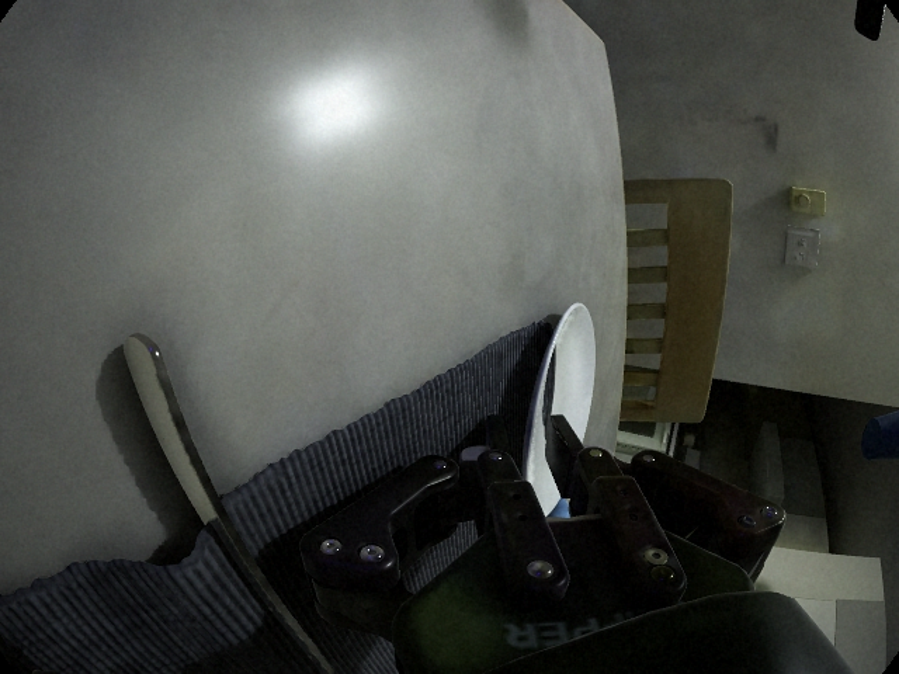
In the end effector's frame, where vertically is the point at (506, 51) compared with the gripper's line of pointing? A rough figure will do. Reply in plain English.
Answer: It's 18 centimetres up.
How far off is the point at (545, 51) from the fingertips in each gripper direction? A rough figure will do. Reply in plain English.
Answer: To get to the point at (545, 51): 2 centimetres to the right, 21 centimetres up and 6 centimetres forward.
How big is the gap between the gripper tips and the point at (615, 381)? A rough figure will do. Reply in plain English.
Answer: It measures 33 centimetres.
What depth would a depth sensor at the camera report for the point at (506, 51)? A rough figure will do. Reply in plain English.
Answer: It's roughly 15 centimetres from the lens.
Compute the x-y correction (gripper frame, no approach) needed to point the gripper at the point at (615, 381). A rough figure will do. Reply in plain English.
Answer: The in-plane displacement from the gripper axis to the point at (615, 381) amounts to 17 centimetres to the right and 7 centimetres down.
